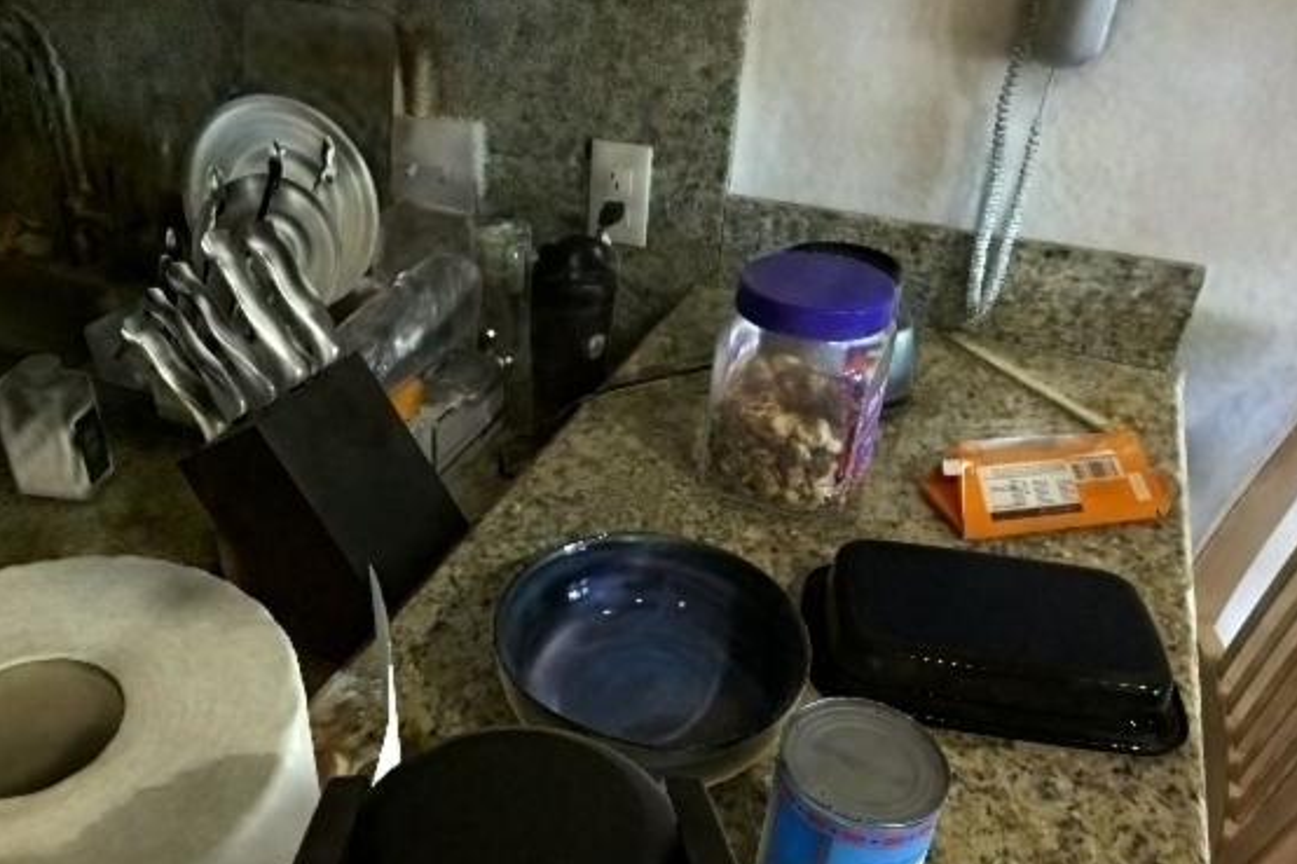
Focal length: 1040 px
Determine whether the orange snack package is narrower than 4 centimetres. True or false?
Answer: False
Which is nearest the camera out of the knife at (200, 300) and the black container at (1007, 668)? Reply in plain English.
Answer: The black container is closest.
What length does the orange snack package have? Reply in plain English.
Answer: around 19.4 centimetres
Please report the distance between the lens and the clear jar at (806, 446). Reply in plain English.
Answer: That's 77.0 centimetres.
